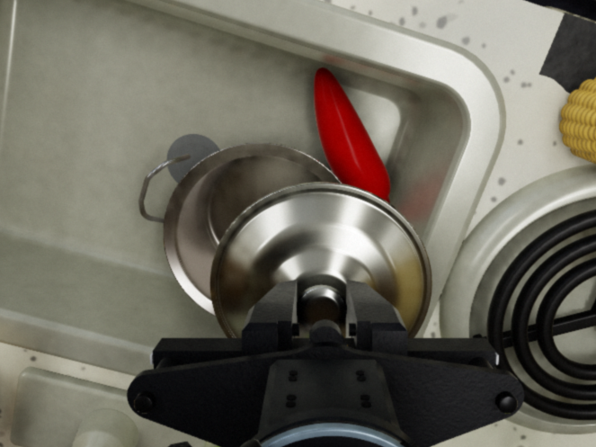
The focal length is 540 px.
What distance separates the point at (71, 357) from the camera, in cm? Round it.

27

What distance separates the point at (182, 303) from the camera, in cm? Round it.

31

What distance separates the point at (435, 418) from the camera, in cm? Round it.

14

What distance separates the point at (48, 154) from the camera, in cm? Round it.

31

What distance separates the point at (273, 279) from the camera, in cm? Round it.

21

